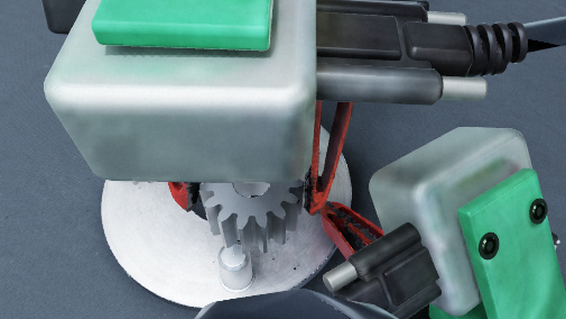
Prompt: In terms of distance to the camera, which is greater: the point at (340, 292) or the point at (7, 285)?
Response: The point at (7, 285).

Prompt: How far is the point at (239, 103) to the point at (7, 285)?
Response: 219mm.

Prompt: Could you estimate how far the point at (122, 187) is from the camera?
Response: 253mm.

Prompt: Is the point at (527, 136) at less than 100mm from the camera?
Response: No.

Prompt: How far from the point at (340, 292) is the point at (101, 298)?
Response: 157mm.

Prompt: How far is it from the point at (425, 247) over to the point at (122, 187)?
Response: 185mm.

